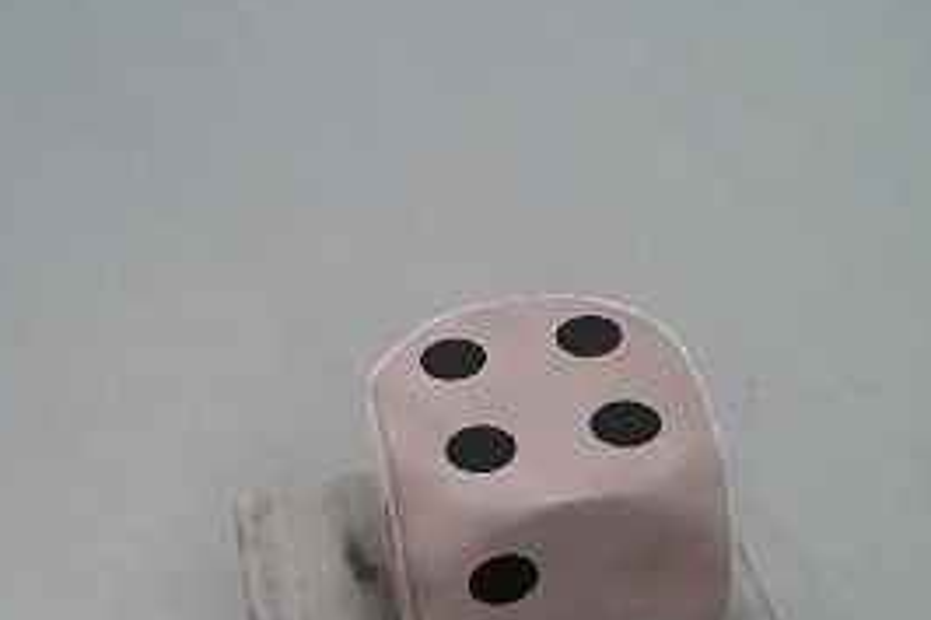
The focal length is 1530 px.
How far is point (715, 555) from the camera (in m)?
0.12
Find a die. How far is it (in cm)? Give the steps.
Pixel: (582, 597)
Endpoints: (385, 532), (723, 476)
Apparent span = √((723 - 385)² + (532 - 476)²) = 343 px
Real span ≈ 2.7 cm
Distance from the camera = focal length · real span / apparent span = 1530 · 2.7 / 343 = 12.0 cm
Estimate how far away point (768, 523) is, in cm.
21.5
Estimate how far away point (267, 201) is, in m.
0.29
